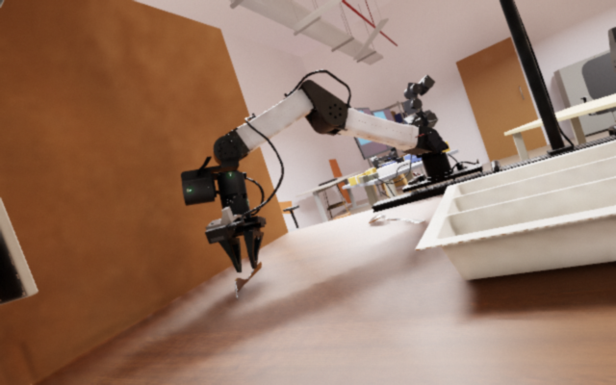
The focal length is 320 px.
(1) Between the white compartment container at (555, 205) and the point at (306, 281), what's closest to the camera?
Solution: The white compartment container at (555, 205).
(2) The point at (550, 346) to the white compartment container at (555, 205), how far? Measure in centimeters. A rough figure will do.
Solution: Approximately 20 centimetres.
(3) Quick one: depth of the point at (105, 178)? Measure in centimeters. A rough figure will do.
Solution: Approximately 68 centimetres.
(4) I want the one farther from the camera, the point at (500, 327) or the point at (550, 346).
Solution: The point at (500, 327).
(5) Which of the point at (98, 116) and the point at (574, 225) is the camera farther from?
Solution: The point at (98, 116).
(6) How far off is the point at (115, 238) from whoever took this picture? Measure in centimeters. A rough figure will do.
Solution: Approximately 66 centimetres.
